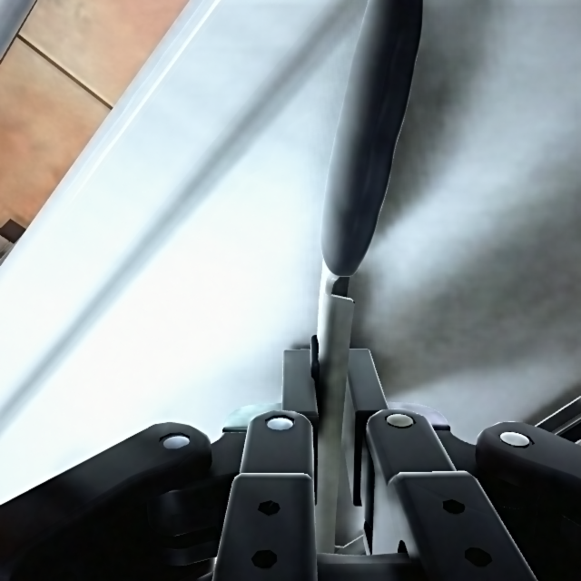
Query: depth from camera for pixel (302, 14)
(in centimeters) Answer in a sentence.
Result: In this image, the depth of pixel (302, 14) is roughly 10.5 cm.
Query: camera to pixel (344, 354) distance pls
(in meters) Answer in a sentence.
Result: Seen from the camera, pixel (344, 354) lies at a depth of 0.122 m.
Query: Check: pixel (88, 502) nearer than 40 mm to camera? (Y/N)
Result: N
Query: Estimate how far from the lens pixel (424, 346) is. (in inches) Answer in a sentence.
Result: Pixel (424, 346) lies at roughly 5.9 in from the camera.
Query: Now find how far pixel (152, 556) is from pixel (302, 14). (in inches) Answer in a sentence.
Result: In the real scene, pixel (302, 14) and pixel (152, 556) are separated by 4.0 in, point to point.
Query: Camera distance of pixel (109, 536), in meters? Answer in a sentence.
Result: The distance between the lens and pixel (109, 536) is 0.094 m.
